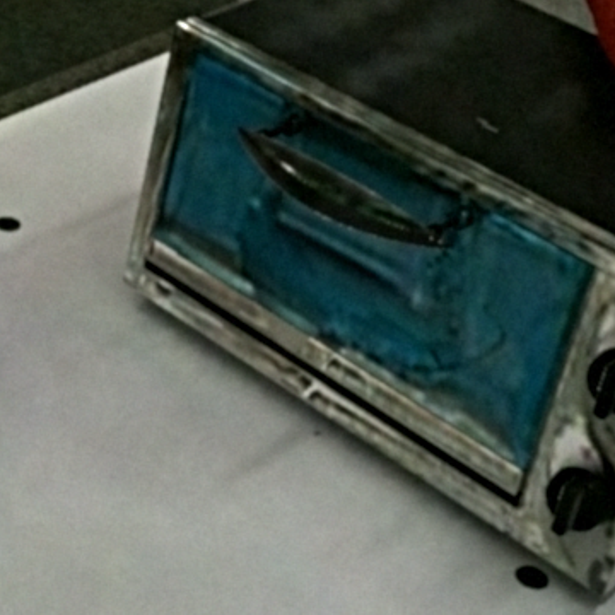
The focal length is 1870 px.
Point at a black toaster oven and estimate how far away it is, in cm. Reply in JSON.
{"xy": [398, 106], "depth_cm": 110.6}
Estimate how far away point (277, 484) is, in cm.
111.8
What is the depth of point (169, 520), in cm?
108.2
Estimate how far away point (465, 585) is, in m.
1.06
